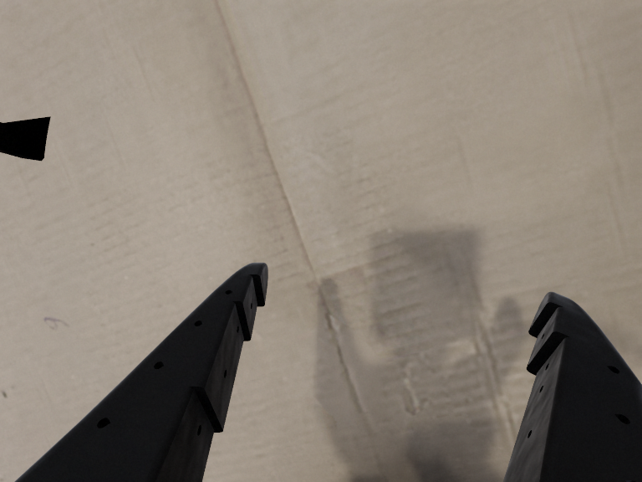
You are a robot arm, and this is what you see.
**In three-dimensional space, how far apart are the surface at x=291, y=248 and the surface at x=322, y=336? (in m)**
~0.044 m

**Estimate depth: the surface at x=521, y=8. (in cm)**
About 10.8 cm.

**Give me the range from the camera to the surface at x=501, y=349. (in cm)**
The camera is 12.5 cm from the surface at x=501, y=349.

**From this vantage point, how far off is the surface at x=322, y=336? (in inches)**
The depth is 5.4 in.

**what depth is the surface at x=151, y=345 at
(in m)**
Depth: 0.153 m.

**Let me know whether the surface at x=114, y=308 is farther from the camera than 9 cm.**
yes

